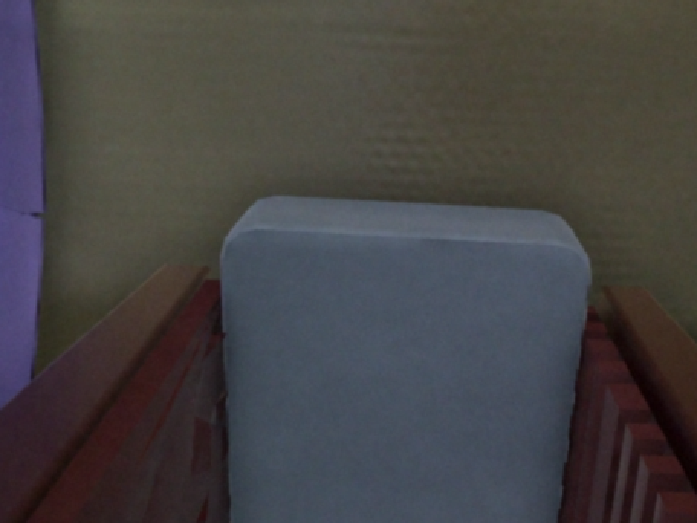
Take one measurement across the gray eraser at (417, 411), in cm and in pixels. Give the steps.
Actual size ≈ 2.7 cm
Edges: (226, 403), (571, 418)
Size in the image = √((571 − 226)² + (418 − 403)²) = 345 px
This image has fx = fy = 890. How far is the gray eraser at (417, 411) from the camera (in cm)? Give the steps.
Depth = focal length × actual size / size in the image = 890 × 2.7 / 345 = 7.0 cm
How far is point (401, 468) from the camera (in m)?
0.072
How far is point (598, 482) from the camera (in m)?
0.061
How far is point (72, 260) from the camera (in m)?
0.092
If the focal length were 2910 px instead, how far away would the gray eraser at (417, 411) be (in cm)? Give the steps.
Depth = focal length × actual size / size in the image = 2910 × 2.7 / 345 = 22.8 cm
